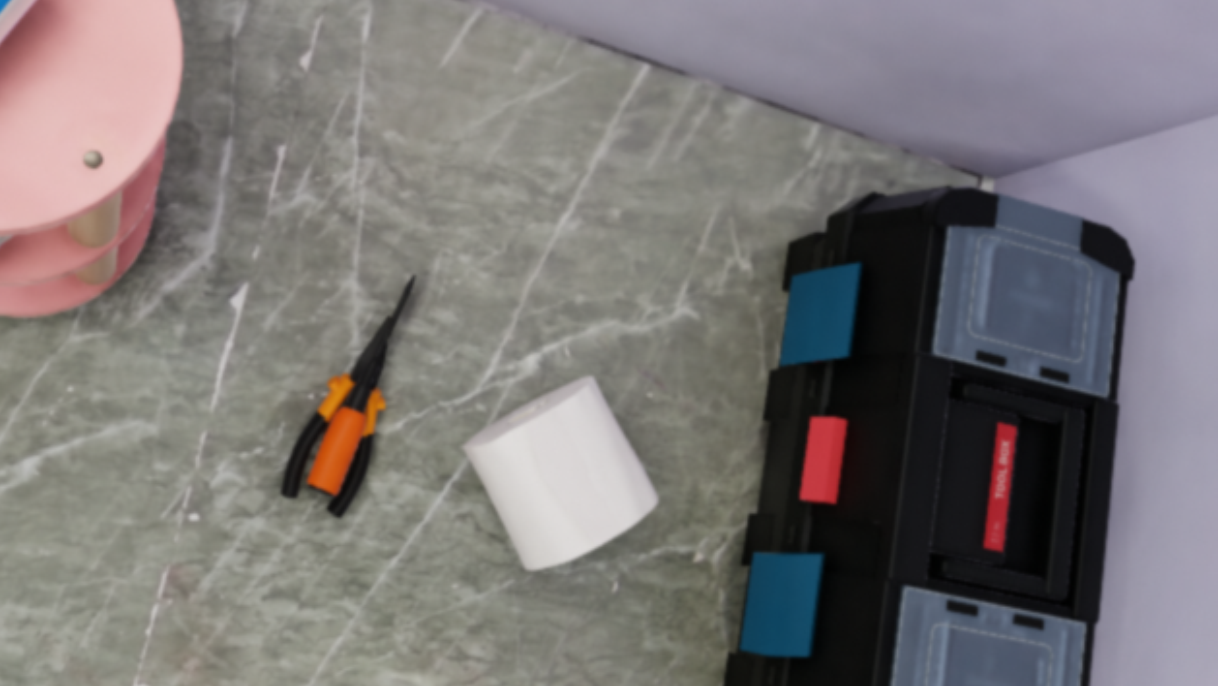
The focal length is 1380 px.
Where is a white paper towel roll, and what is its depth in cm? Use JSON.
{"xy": [564, 464], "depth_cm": 96.6}
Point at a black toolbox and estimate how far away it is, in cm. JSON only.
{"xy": [911, 644], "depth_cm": 90.9}
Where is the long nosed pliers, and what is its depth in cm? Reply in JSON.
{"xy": [326, 413], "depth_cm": 101.8}
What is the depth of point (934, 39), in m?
1.01
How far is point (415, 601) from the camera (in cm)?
103.2
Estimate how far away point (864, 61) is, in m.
1.07
